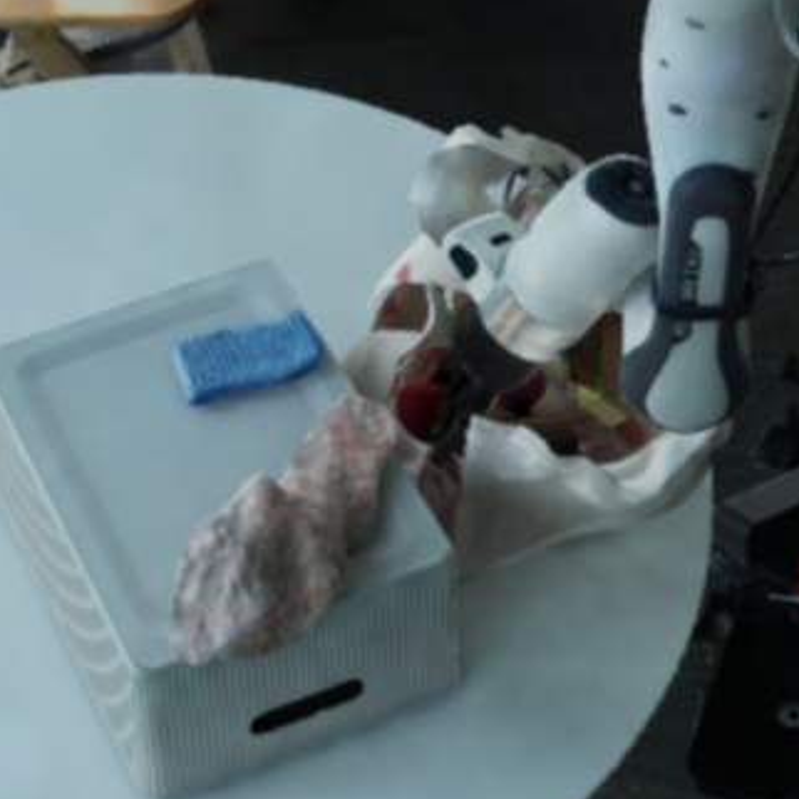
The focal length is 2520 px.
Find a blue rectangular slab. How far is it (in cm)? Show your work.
Location: (269, 358)
Opposite edges: (178, 376), (317, 337)
Size in pixels = sqrt((317 - 178)^2 + (376 - 337)^2) = 144 px
Real size ≈ 11.7 cm
Distance from the camera = focal length * real size / size in pixels = 2520 * 11.7 / 144 = 204.8 cm
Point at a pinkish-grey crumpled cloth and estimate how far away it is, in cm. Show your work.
Location: (296, 544)
Opposite edges: (238, 489), (337, 595)
Size in pixels = sqrt((337 - 238)^2 + (595 - 489)^2) = 145 px
Real size ≈ 10.9 cm
Distance from the camera = focal length * real size / size in pixels = 2520 * 10.9 / 145 = 189.4 cm
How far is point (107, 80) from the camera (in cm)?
251.2
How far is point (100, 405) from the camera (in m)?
2.03
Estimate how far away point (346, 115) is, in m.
2.47
